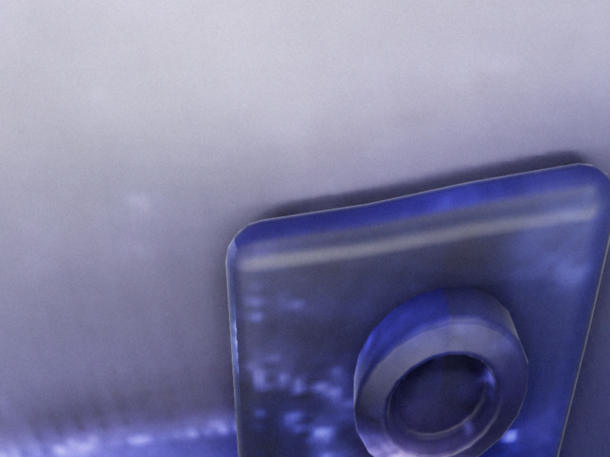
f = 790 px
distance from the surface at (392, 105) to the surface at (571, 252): 0.032 m
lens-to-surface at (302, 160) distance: 0.118 m
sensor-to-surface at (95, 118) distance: 0.116 m
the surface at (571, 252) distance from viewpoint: 0.109 m
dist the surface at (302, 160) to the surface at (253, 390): 0.036 m
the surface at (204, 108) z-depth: 0.115 m
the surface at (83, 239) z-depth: 0.125 m
